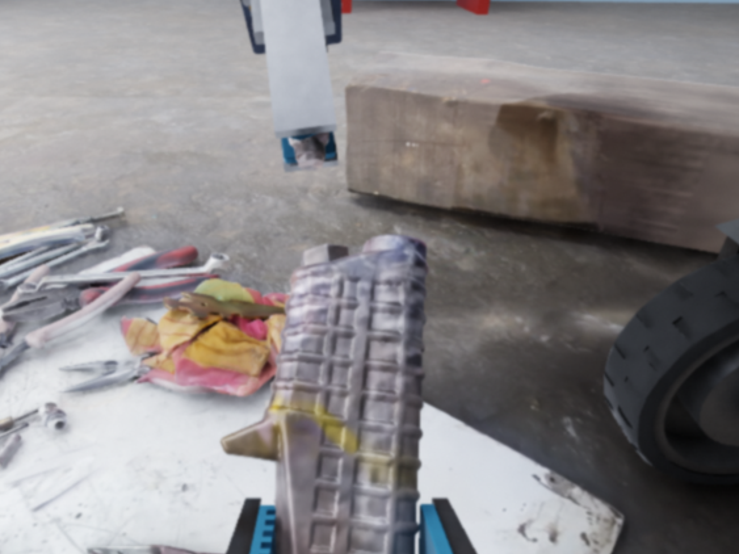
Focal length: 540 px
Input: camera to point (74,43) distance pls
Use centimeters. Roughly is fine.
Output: 163 cm
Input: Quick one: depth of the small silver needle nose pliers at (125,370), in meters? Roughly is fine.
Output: 0.41 m
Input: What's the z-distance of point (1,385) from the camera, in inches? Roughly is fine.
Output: 16 in
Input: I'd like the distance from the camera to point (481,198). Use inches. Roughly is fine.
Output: 26 in
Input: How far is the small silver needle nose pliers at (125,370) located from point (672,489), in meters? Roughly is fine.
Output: 0.41 m
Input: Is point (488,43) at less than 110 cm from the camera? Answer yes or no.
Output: no
